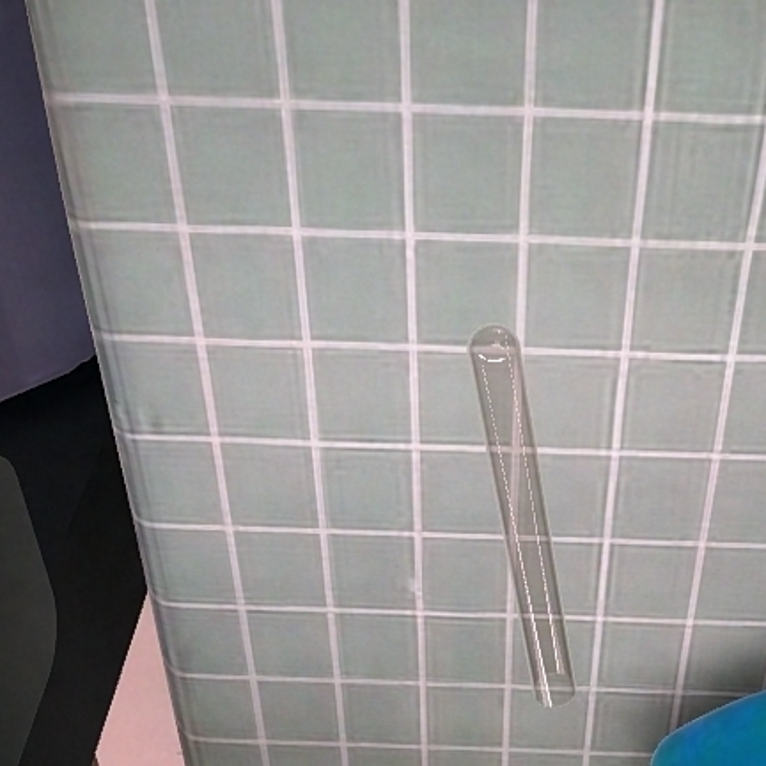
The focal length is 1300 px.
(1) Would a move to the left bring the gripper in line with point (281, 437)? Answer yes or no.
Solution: yes
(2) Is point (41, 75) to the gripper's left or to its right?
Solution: left
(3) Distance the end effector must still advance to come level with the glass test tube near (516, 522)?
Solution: 28.0 cm
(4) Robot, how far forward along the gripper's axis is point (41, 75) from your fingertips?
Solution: 30.7 cm
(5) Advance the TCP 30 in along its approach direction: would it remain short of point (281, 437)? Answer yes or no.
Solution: no
